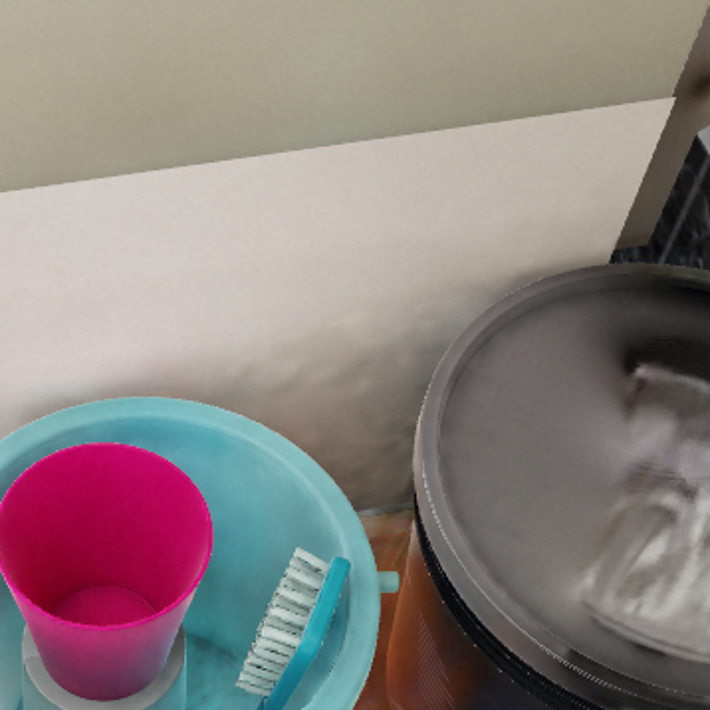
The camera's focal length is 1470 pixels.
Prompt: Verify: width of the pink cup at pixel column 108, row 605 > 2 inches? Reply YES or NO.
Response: YES

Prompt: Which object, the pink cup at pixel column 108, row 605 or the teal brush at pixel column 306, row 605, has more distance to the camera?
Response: the pink cup

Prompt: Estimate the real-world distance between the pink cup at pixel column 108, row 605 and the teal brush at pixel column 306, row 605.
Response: 5.0 inches

